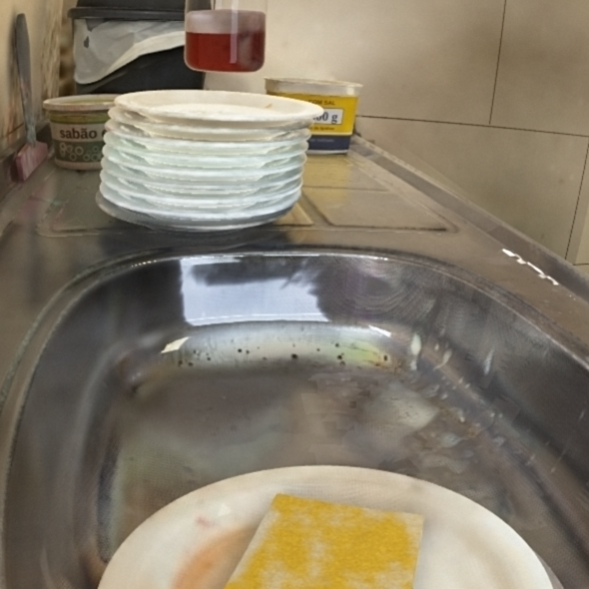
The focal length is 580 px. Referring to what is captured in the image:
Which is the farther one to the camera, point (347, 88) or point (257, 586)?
point (347, 88)

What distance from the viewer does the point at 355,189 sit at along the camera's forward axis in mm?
709

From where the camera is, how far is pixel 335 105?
0.85 metres

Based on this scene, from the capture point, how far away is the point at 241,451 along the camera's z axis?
408mm

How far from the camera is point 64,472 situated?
0.32 metres

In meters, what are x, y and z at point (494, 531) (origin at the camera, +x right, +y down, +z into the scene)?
(0.095, 0.119, 0.256)

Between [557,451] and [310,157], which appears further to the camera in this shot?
[310,157]

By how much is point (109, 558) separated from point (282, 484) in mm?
109

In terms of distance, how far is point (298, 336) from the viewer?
0.52 metres

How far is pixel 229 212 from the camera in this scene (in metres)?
0.47

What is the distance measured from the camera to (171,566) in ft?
0.82

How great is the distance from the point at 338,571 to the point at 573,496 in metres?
0.20

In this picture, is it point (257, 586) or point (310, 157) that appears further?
point (310, 157)

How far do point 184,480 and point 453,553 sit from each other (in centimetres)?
18.9

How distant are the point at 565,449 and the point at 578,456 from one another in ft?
0.04

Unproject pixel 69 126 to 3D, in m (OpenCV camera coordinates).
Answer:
(-0.288, -0.204, 0.669)

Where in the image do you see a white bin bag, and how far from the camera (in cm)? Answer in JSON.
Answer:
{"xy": [136, 35], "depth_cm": 72.4}

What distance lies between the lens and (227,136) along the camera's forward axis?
45.9cm
